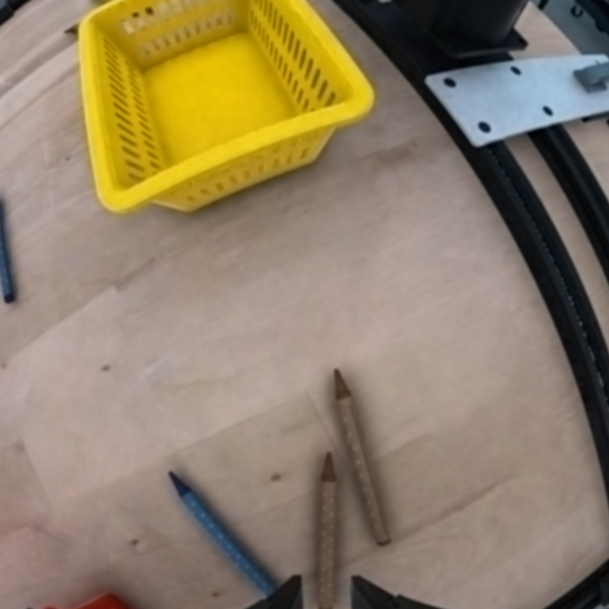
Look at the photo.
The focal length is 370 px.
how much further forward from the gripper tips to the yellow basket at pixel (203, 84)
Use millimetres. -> 35
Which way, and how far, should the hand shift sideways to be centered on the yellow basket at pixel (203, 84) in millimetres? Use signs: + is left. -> 72
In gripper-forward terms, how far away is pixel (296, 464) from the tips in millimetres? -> 36
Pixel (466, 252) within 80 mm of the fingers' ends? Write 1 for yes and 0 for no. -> 0
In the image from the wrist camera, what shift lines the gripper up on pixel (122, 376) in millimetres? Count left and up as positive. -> 104, 86
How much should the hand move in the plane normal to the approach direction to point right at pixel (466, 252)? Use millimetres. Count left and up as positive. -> -73, 150
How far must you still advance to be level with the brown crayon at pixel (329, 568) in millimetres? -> 27
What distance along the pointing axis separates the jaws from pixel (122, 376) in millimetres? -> 36
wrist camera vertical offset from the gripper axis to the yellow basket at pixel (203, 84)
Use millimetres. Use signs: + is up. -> 261
